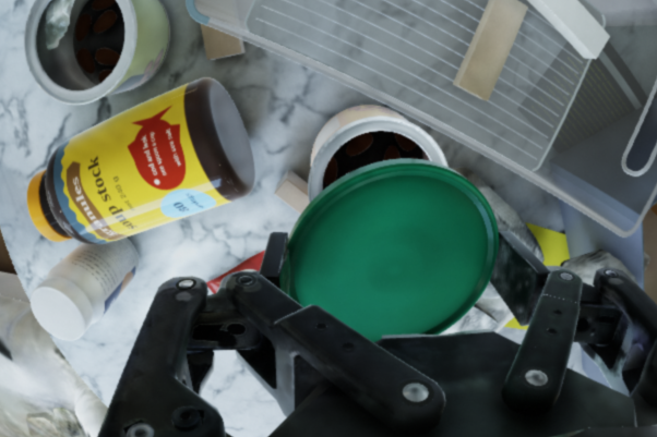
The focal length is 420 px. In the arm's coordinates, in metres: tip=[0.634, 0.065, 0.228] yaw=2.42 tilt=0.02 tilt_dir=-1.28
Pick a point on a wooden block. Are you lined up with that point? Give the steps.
Wooden block: at (492, 33)
Going straight down, the gripper lands at: (358, 158)
Error right in the picture ≈ 0.089 m
Error up in the picture ≈ 0.096 m
Picture right, in the arm's axes = (cos(yaw), sin(yaw)) = (cos(2.42), sin(2.42)) = (-0.751, 0.661)
Picture up, in the arm's axes = (-sin(yaw), cos(yaw)) = (-0.661, -0.751)
Move = error right * picture right + error up * picture up = 0.089 * (-0.751, 0.661) + 0.096 * (-0.661, -0.751) = (-0.130, -0.013) m
New position = tip + move = (0.634, 0.065) + (-0.130, -0.013) = (0.504, 0.052) m
Distance to move = sqrt((-0.130)^2 + (-0.013)^2) = 0.131 m
Lined up (within 0.02 m)? 0.131 >= 0.02, so no
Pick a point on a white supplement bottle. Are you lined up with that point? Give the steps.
White supplement bottle: at (115, 261)
Going straight down, the gripper lands at: (358, 158)
Error right in the picture ≈ -0.184 m
Error up in the picture ≈ -0.073 m
Picture right, in the arm's axes = (cos(yaw), sin(yaw)) = (cos(2.42), sin(2.42)) = (-0.751, 0.661)
Picture up, in the arm's axes = (-sin(yaw), cos(yaw)) = (-0.661, -0.751)
Move = error right * picture right + error up * picture up = -0.184 * (-0.751, 0.661) + (-0.073) * (-0.661, -0.751) = (0.186, -0.067) m
New position = tip + move = (0.634, 0.065) + (0.186, -0.067) = (0.820, -0.002) m
Distance to move = sqrt(0.186^2 + (-0.067)^2) = 0.198 m
Lined up (within 0.02 m)? 0.198 >= 0.02, so no
